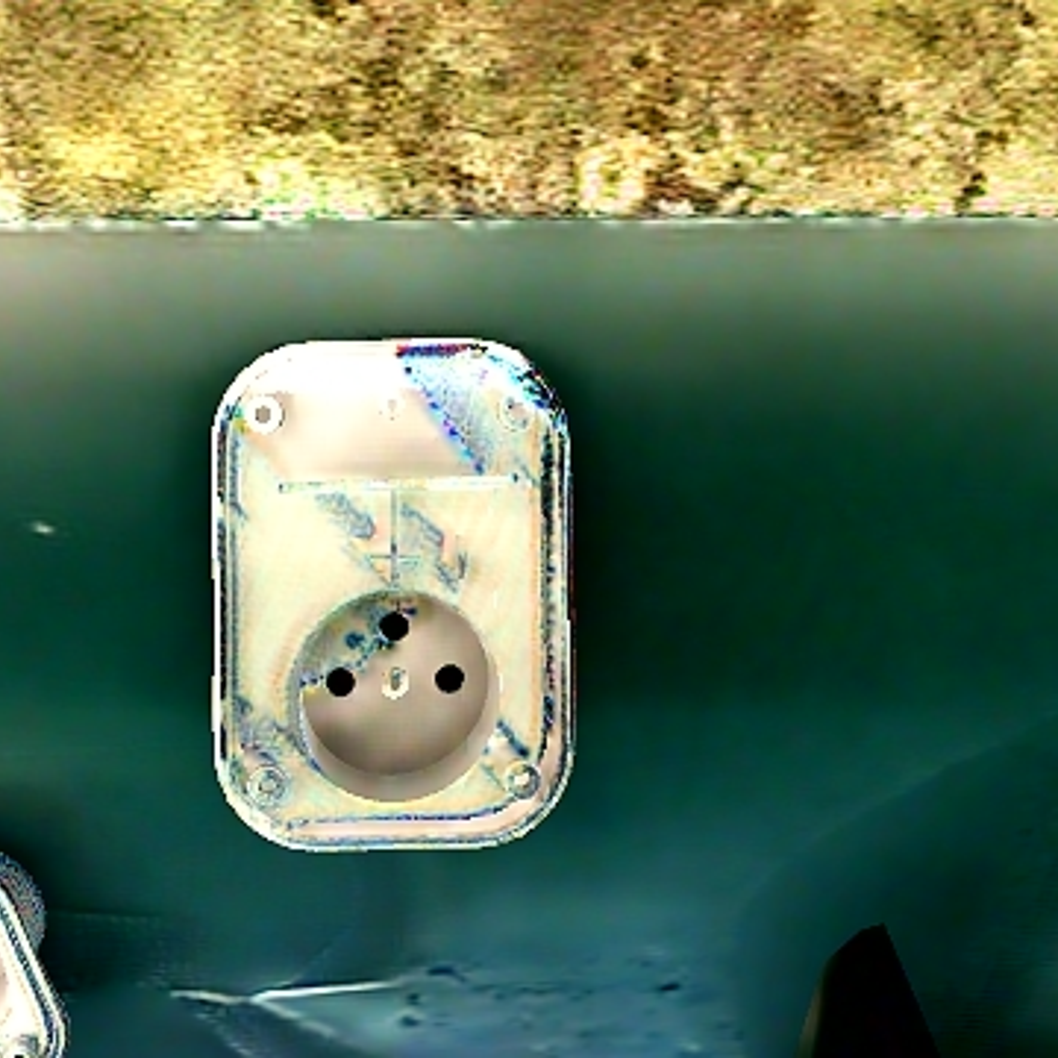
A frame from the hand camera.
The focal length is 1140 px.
To fit around the white housing seen at [404, 459], the fingers should spread 5.7 cm.
Measured from the camera, the white housing seen at [404, 459] is 18.2 cm away.
The length of the white housing seen at [404, 459] is about 8.1 cm.
